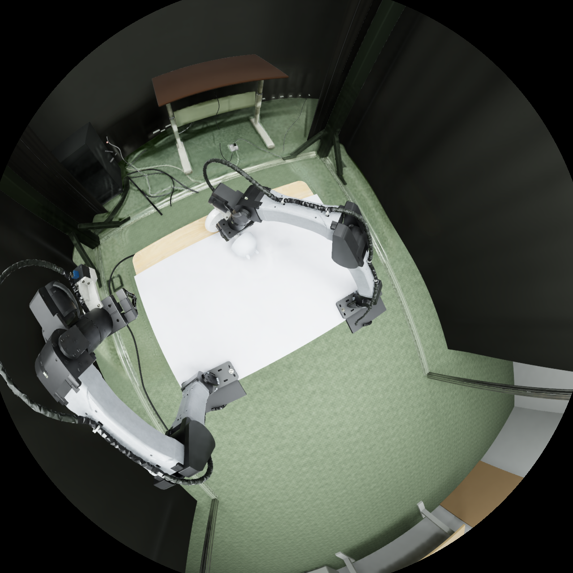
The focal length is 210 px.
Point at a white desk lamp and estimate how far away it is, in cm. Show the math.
Position in the image: (246, 242)
Opposite edges: (240, 235), (247, 259)
Span in the image = √((247 − 240)² + (259 − 235)²) = 25 px
True span ≈ 8.2 cm
Depth = focal length × true span ÷ span in the image = 210 × 8.2 ÷ 25 = 68.9 cm
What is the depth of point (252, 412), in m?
1.14
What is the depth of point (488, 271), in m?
0.83
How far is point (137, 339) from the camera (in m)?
1.10
